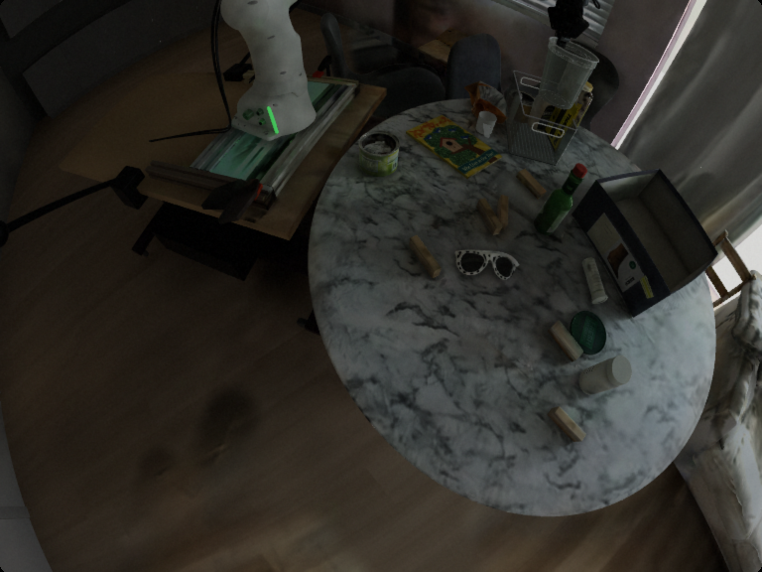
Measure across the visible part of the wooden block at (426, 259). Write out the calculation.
True span ~ 8.1 cm
Endpoints: (411, 237), (438, 275)
Apparent span = sqrt((438 - 411)**2 + (275 - 237)**2) = 47 px
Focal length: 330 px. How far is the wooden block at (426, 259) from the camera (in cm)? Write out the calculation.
Distance from the camera = focal length * true span / apparent span = 330 * 8.1 / 47 = 56.9 cm
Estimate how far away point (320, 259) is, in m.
0.566
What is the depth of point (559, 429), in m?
0.442
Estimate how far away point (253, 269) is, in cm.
139.2
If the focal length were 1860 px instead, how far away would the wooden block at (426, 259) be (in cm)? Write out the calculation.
Distance from the camera = focal length * true span / apparent span = 1860 * 8.1 / 47 = 320.6 cm
